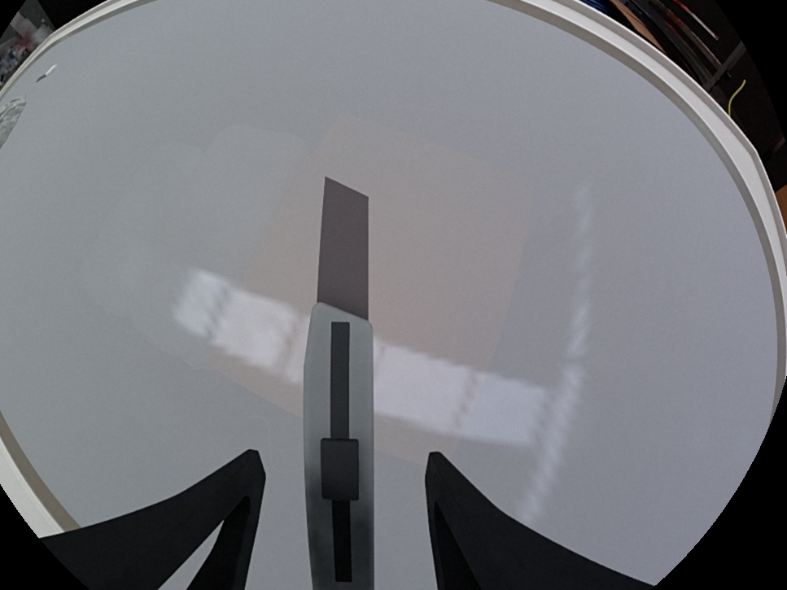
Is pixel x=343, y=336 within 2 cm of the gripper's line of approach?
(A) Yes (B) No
(B) No

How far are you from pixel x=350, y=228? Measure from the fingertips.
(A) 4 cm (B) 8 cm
(B) 8 cm

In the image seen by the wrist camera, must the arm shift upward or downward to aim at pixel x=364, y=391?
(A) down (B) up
(B) up

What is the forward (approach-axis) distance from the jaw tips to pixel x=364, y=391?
2 cm.

